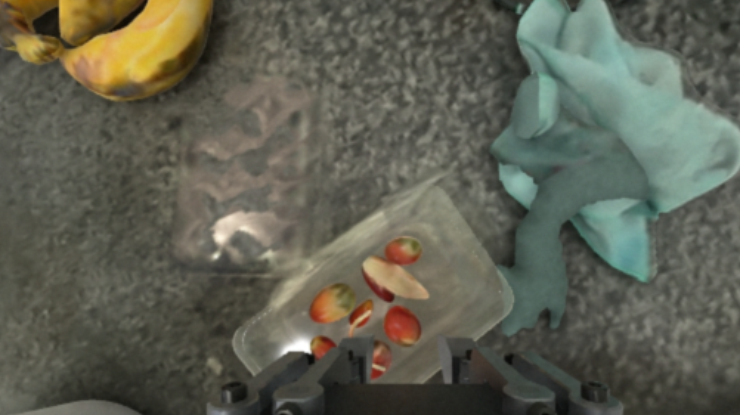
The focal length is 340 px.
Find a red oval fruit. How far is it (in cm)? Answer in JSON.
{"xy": [403, 330], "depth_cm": 20.8}
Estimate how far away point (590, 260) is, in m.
0.232
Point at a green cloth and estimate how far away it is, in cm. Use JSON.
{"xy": [594, 138], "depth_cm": 20.8}
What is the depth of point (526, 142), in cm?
21.0
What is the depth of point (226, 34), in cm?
24.2
